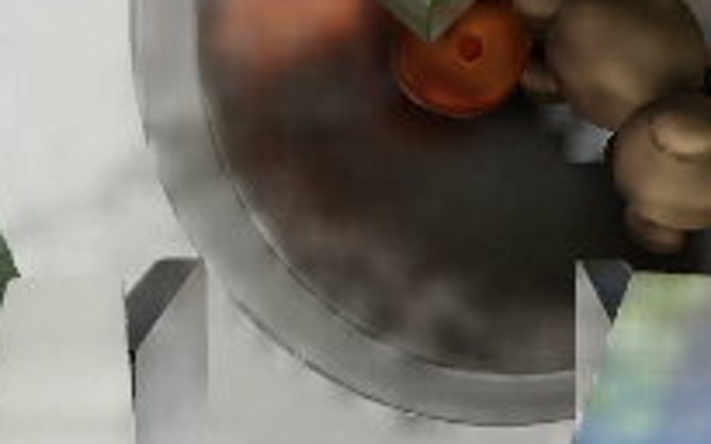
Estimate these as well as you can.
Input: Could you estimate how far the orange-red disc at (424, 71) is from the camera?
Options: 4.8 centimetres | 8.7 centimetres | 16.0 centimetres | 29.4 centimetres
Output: 29.4 centimetres
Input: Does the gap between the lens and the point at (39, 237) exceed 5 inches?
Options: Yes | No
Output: Yes
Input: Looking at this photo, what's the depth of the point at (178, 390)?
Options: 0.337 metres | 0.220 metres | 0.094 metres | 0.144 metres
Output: 0.144 metres
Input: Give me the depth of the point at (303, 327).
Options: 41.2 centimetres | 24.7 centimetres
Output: 24.7 centimetres
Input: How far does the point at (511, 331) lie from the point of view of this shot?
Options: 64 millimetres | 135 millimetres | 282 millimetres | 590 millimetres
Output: 282 millimetres
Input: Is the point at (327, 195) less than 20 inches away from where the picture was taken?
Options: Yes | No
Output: Yes
